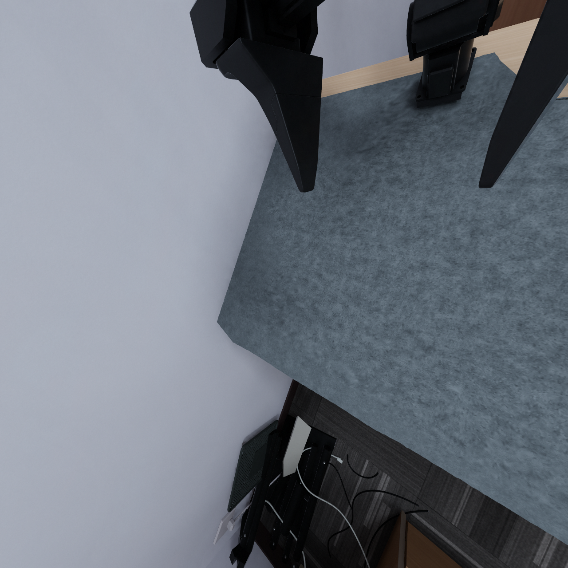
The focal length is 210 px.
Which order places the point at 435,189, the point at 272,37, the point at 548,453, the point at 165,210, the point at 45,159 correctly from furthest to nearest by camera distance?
the point at 165,210, the point at 435,189, the point at 45,159, the point at 548,453, the point at 272,37

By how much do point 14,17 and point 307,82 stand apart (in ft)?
1.165

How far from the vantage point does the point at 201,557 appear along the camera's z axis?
3.000 feet

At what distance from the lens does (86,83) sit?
27.2 cm

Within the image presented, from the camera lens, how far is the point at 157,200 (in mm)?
377

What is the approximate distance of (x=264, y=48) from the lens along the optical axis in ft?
0.332

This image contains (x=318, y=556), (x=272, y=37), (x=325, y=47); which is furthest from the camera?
(x=318, y=556)

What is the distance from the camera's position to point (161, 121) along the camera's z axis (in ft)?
1.133

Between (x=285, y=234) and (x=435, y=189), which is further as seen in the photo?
(x=285, y=234)

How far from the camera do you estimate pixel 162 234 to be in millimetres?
400

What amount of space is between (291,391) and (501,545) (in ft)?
2.948

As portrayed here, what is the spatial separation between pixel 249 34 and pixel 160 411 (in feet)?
2.198

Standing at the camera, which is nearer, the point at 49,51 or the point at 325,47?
the point at 49,51

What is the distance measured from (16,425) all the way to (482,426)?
26.10 inches

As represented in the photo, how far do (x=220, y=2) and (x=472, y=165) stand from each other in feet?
1.242

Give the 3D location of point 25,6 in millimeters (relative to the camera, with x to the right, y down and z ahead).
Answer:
(-277, -297, 223)

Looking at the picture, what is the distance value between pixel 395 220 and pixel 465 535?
123.7 cm

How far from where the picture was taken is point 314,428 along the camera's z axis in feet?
3.688

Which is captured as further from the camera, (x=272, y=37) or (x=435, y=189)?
(x=435, y=189)

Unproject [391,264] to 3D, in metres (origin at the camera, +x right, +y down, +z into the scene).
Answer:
(0.178, -0.033, 0.347)

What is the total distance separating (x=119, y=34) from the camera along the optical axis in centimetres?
28.1

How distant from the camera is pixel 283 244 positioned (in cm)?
46.8

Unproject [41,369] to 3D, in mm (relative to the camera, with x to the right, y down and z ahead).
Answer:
(-374, 133, 322)
